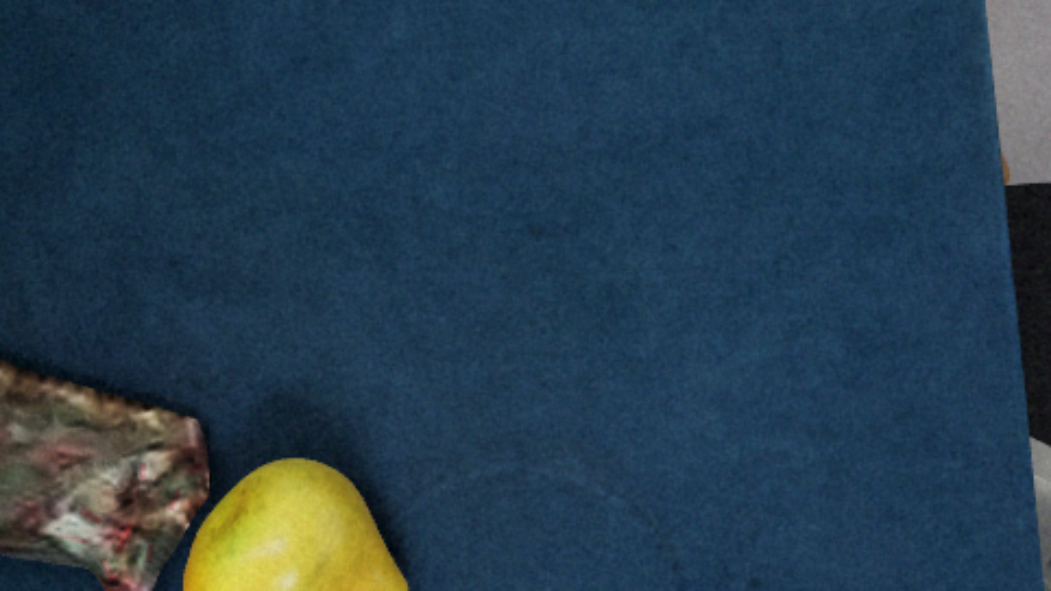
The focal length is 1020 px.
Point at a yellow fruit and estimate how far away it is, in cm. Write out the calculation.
Pixel: (336, 570)
Edges: (190, 555), (383, 541)
Size in the image = √((383 - 190)² + (555 - 541)²) = 194 px
Physical size ≈ 7.9 cm
Depth = focal length · physical size / size in the image = 1020 · 7.9 / 194 = 41.5 cm
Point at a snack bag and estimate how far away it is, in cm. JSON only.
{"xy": [118, 483], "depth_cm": 44.4}
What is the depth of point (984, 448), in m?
0.463
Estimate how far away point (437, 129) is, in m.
0.455
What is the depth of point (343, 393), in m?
0.465
